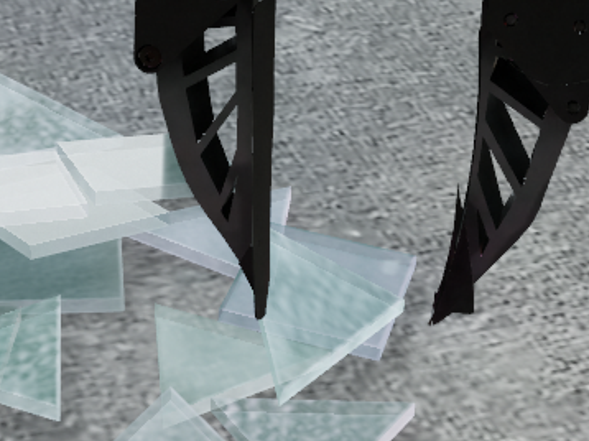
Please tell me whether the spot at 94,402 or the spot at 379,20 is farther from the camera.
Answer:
spot at 379,20
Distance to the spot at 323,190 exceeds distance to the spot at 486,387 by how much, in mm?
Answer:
96
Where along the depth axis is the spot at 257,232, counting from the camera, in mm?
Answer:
516
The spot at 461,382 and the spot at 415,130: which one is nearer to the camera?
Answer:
spot at 461,382
